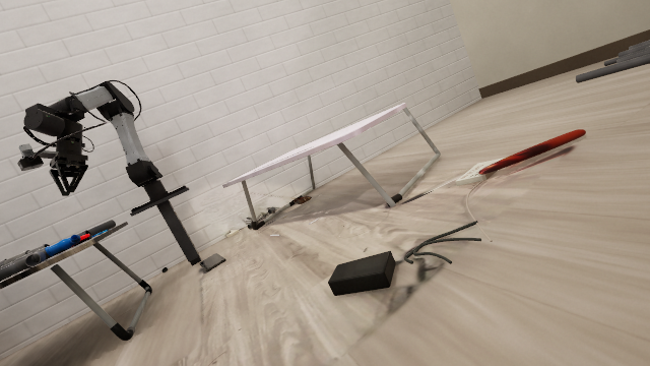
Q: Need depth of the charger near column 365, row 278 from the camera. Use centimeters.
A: 49.1 cm
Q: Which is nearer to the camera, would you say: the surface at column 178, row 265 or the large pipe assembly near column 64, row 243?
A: the large pipe assembly near column 64, row 243
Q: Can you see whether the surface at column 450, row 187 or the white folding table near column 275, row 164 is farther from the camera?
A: the white folding table near column 275, row 164
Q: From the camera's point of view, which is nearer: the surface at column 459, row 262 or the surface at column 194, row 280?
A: the surface at column 459, row 262
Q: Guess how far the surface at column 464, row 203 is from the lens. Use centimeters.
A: 65.2 cm
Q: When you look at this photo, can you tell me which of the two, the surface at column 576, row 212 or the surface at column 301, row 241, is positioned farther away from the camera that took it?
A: the surface at column 301, row 241
